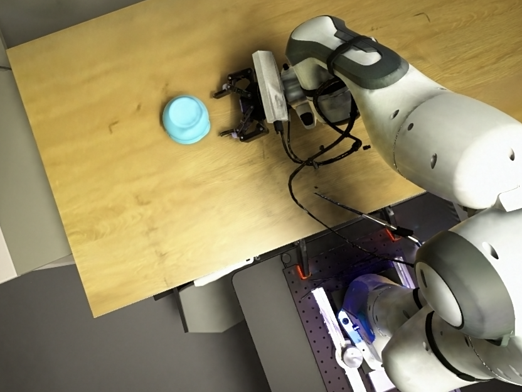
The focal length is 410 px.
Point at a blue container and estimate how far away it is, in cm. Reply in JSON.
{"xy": [176, 116], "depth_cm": 86.4}
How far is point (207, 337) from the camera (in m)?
1.76
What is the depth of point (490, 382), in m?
1.02
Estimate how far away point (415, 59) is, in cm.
95.5
